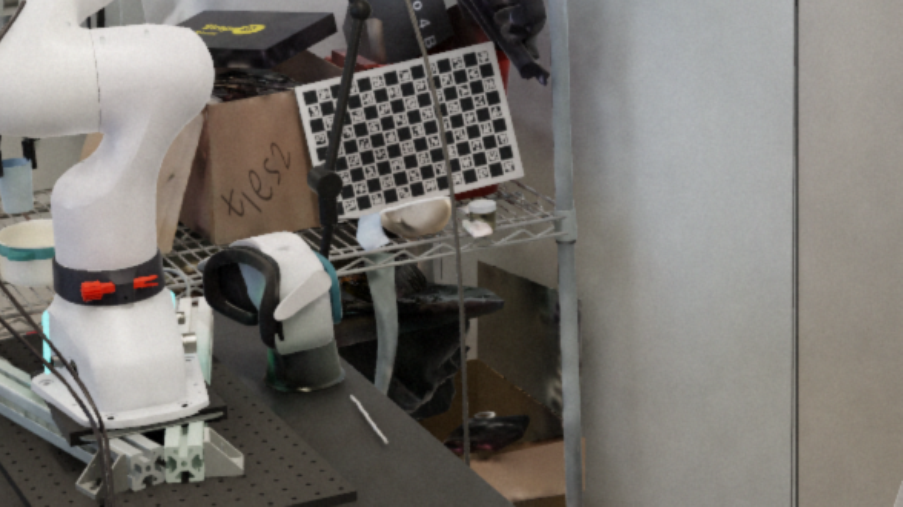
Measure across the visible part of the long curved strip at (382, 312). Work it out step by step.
Physical span ~ 16.8 cm
Opposite edges: (380, 269), (388, 387)
Span in pixels = sqrt((388 - 380)**2 + (387 - 269)**2) = 118 px
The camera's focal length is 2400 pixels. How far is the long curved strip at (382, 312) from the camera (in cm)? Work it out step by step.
Depth = focal length * physical span / span in pixels = 2400 * 16.8 / 118 = 341.7 cm
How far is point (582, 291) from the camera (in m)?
3.64
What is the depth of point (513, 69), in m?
3.75
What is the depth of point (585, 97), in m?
3.53
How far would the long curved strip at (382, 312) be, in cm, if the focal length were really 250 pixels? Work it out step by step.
Depth = focal length * physical span / span in pixels = 250 * 16.8 / 118 = 35.6 cm
